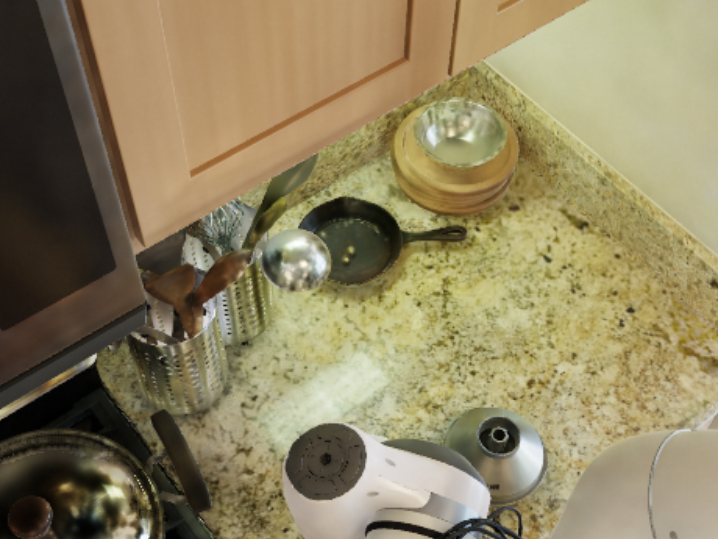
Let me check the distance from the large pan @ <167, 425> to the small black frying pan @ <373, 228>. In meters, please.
0.49

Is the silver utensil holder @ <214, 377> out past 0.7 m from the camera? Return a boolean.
True

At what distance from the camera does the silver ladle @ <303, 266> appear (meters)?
1.25

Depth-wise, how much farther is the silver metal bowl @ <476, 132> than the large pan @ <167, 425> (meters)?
0.34

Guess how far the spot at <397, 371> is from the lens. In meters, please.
1.43

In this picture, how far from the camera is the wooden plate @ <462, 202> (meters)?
1.54

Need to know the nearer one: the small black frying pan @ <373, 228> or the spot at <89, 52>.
spot at <89, 52>

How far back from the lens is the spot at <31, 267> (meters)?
0.73

